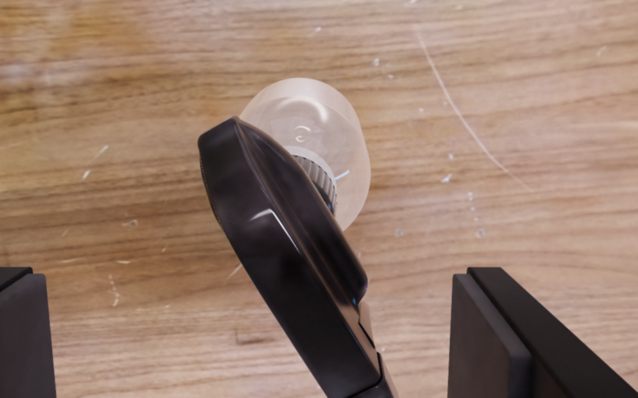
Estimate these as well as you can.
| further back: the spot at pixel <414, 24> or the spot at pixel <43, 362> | The spot at pixel <414, 24>. |
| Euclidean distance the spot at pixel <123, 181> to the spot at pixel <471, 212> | 0.19 m. |
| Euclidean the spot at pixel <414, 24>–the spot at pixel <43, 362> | 0.25 m. |
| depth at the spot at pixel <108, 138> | 0.33 m. |
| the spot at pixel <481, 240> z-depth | 0.34 m. |
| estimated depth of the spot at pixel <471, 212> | 0.34 m. |
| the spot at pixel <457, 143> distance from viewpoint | 0.33 m. |
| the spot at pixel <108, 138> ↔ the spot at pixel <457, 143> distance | 0.19 m. |
